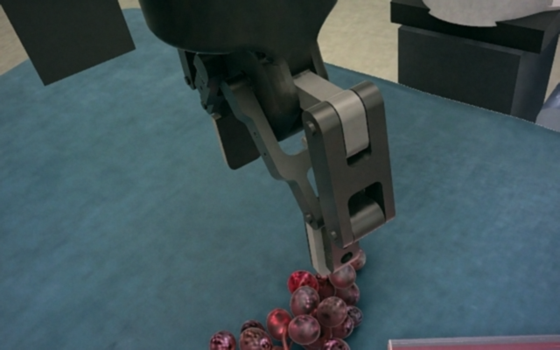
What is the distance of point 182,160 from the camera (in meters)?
0.495

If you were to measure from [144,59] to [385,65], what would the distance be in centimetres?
137.6

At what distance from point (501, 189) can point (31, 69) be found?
0.575 meters

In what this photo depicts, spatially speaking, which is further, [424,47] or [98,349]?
[424,47]

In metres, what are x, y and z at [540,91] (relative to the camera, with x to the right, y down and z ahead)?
(0.328, -0.105, 0.666)

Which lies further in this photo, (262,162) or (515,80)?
(515,80)

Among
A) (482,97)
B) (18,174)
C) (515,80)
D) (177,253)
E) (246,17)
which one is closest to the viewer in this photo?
(246,17)

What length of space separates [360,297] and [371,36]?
1.820m

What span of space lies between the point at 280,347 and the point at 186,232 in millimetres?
152

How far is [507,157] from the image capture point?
43.3 centimetres

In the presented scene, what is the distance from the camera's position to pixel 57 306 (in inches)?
15.51

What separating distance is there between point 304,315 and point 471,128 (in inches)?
10.05

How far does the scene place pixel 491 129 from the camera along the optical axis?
0.460 meters

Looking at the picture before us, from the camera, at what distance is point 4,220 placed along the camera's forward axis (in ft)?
1.550

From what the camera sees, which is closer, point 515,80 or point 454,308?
point 454,308

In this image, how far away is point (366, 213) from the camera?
0.194 meters

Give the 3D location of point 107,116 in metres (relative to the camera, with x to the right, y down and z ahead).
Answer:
(-0.186, -0.063, 0.568)

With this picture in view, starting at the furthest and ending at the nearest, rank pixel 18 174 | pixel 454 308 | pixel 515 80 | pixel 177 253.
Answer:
1. pixel 515 80
2. pixel 18 174
3. pixel 177 253
4. pixel 454 308

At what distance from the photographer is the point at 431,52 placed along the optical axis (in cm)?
60.1

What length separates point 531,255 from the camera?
363 mm

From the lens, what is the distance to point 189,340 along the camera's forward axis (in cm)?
35.6

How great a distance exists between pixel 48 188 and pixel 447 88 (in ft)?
1.464

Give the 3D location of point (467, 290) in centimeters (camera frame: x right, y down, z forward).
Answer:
(12.5, 7.6, 35.1)
